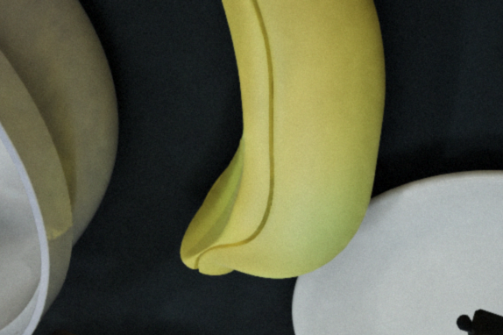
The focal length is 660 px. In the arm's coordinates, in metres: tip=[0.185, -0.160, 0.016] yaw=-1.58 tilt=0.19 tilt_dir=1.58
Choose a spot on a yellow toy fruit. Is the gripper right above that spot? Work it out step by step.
Yellow toy fruit: pixel (300, 188)
Spot straight below the gripper: (324, 142)
Gap right in the image: about -0.005 m
Gap up in the image: about -0.010 m
Image right, in the arm's axes = (cos(yaw), sin(yaw)) = (cos(-1.58), sin(-1.58)) = (-0.009, -1.000)
Image up, in the arm's axes = (-sin(yaw), cos(yaw)) = (1.000, -0.009)
Move = gap right * image right + gap up * image up = -0.005 * (-0.009, -1.000) + (-0.010) * (1.000, -0.009) = (-0.010, 0.005) m
Goal = tip + move = (0.185, -0.160) + (-0.010, 0.005) = (0.175, -0.155) m
Length of the move = sqrt((-0.010)^2 + 0.005^2) = 0.011 m
Lined up (within 0.02 m)? 0.011 < 0.02, so yes
